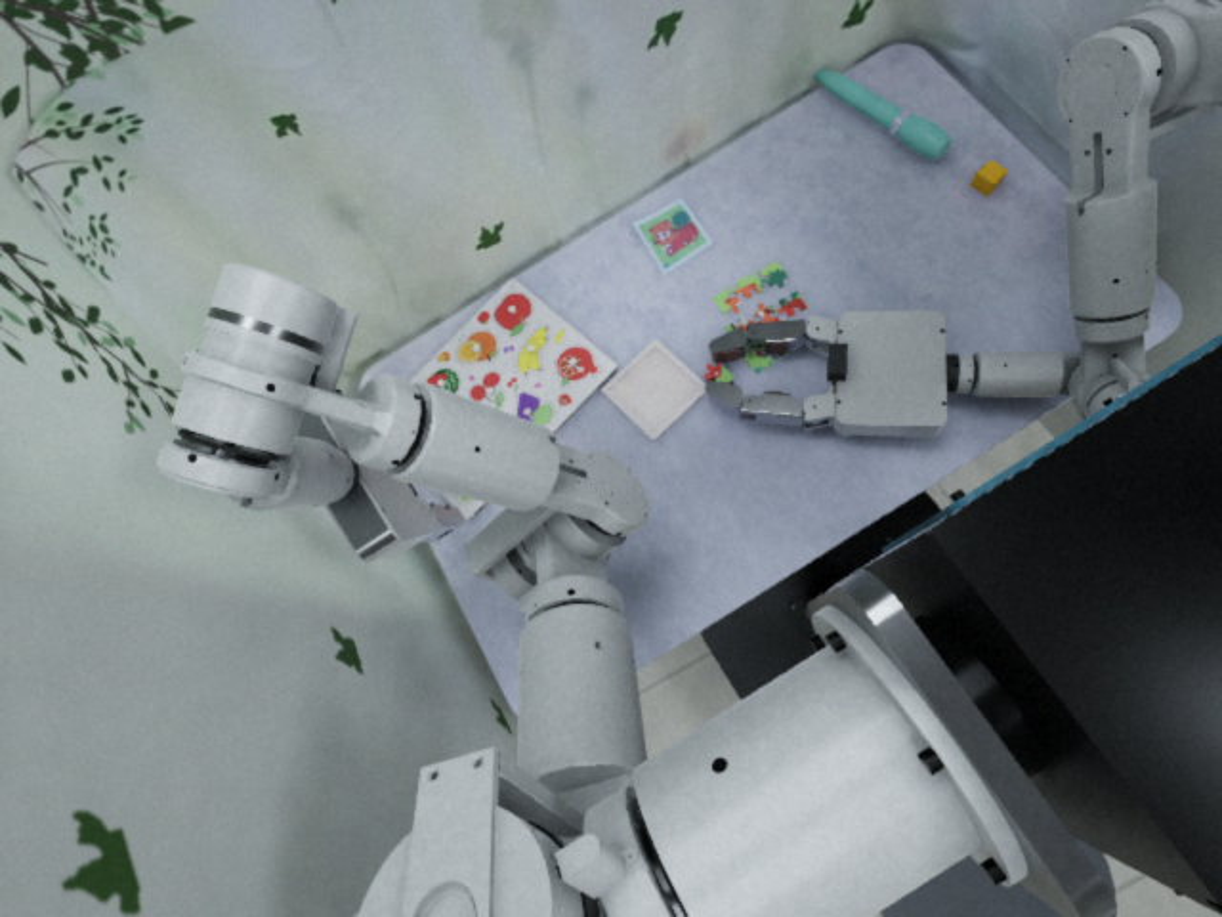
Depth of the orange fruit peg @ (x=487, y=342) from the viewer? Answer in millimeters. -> 1009 mm
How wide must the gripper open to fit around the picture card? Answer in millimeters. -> 86 mm
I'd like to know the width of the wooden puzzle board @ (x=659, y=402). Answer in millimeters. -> 106 mm
